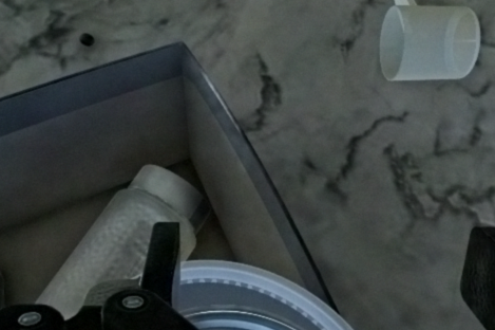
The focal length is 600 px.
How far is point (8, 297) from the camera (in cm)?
33.0
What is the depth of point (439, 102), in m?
0.389
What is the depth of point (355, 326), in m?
0.331
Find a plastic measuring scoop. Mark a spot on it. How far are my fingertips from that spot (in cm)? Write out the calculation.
Where the fingertips would meet: at (317, 237), depth ≈ 17.1 cm
Plastic measuring scoop: at (425, 31), depth ≈ 35.5 cm
Forward = object depth - fingertip depth = 35.5 - 17.1 = 18.4 cm
Right of the fingertips ≈ 9.6 cm
Down from the fingertips ≈ -10.7 cm
Total distance = √(forward² + right² + down²) = √(18.4² + 9.6² + (-10.7)²) = 23.3 cm
